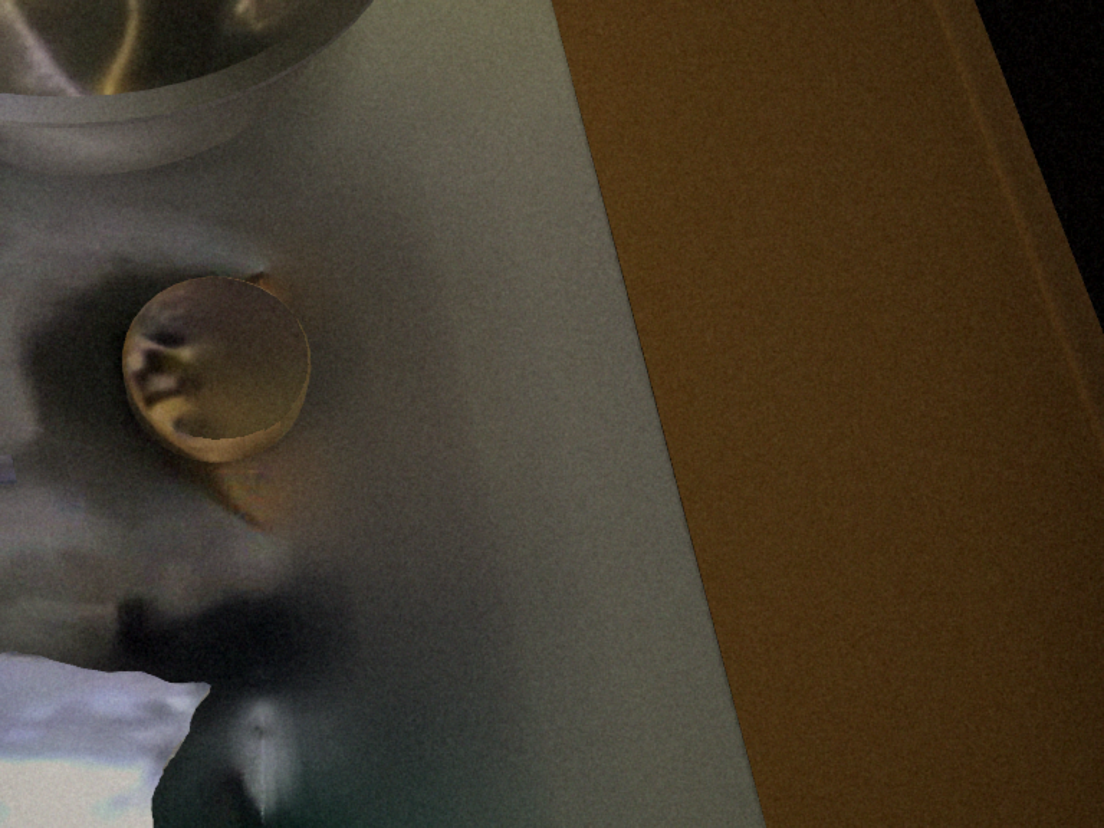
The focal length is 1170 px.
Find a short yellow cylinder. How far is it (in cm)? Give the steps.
Location: (204, 388)
Opposite edges: (122, 370), (310, 370)
Apparent span = 310 - 122 = 188 px
Physical span: about 5.9 cm
Depth = focal length * physical span / apparent span = 1170 * 5.9 / 188 = 36.7 cm
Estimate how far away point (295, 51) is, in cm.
35.6
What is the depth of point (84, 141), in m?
0.360
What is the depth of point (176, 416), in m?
0.371
